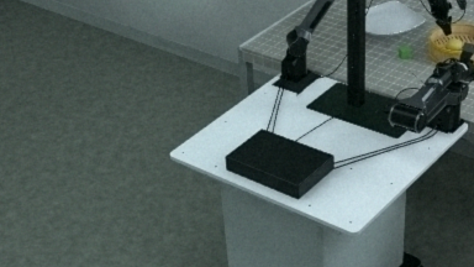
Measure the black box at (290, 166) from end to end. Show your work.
Actual size ≈ 28.9 cm
Edges: (238, 146), (322, 179)
Size in the image = sqrt((322 - 238)^2 + (179 - 146)^2) = 90 px
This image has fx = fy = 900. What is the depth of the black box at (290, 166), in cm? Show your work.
Distance from the camera = focal length * actual size / size in the image = 900 * 28.9 / 90 = 289.0 cm
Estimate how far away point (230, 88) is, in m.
4.713
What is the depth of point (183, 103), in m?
4.645
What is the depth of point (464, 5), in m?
3.043
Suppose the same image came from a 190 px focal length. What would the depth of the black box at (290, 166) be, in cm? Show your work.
Distance from the camera = focal length * actual size / size in the image = 190 * 28.9 / 90 = 61.0 cm
